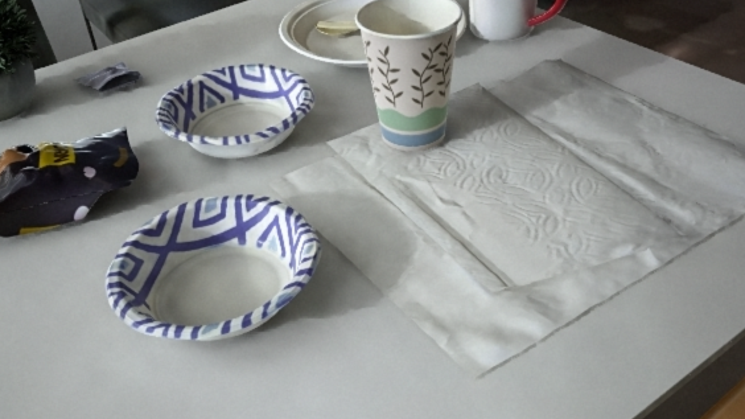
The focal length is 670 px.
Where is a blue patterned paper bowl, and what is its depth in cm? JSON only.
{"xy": [234, 109], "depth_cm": 69.2}
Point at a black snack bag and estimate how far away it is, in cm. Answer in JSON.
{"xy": [107, 168], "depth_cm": 56.0}
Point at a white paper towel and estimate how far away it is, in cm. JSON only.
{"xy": [593, 123], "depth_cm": 61.8}
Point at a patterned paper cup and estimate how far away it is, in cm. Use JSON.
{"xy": [406, 28], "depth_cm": 59.5}
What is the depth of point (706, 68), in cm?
217.8
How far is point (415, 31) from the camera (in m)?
0.596
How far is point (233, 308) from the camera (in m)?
0.481
